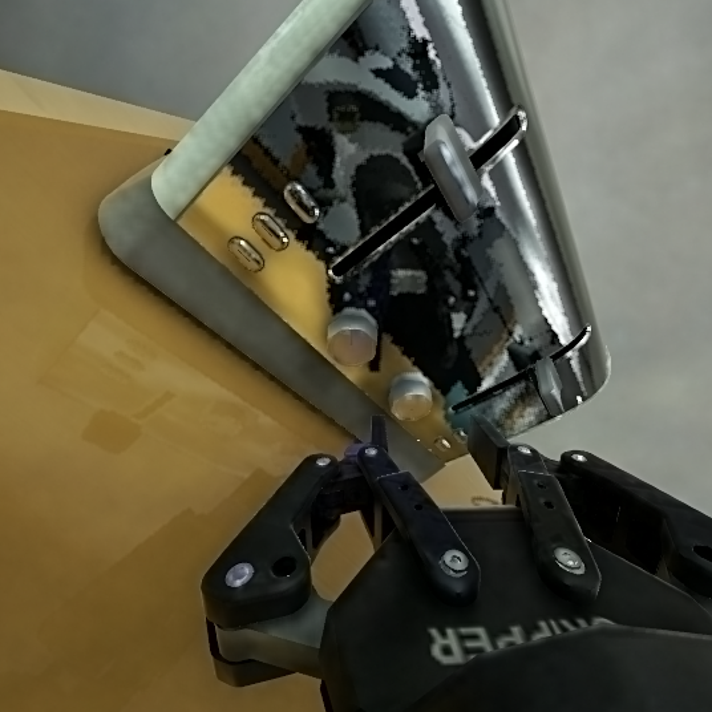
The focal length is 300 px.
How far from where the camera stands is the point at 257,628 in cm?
6.5

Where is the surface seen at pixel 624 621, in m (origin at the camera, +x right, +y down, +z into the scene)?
(0.054, 0.053, 0.054)

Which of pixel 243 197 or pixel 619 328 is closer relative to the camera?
pixel 243 197

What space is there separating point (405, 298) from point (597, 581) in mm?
123

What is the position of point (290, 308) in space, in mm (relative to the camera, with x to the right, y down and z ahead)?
(-31, -23, 157)

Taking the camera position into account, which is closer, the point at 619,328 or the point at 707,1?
the point at 707,1

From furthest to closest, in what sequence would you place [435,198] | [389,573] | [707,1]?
[707,1] → [435,198] → [389,573]

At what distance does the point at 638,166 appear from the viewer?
1.110ft

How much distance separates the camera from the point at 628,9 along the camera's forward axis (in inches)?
11.46

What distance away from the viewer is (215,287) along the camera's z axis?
0.150 meters

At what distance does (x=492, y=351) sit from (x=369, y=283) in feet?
0.270

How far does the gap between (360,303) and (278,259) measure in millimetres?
42

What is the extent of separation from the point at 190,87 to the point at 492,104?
1.540 feet

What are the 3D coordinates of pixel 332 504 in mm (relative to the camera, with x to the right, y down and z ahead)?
(-8, 56, 113)

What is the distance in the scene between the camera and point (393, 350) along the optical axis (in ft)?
0.560

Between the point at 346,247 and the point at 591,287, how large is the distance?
0.437m

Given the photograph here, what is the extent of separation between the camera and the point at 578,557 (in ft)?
0.203

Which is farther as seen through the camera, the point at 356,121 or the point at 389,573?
the point at 356,121

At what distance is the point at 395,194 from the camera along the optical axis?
4.89 inches

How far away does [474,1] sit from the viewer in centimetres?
9.9

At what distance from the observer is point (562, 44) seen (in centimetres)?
31.4

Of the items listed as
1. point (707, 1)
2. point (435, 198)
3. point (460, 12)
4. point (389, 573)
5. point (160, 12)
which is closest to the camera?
point (389, 573)

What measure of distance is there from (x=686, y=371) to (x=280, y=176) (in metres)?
0.629
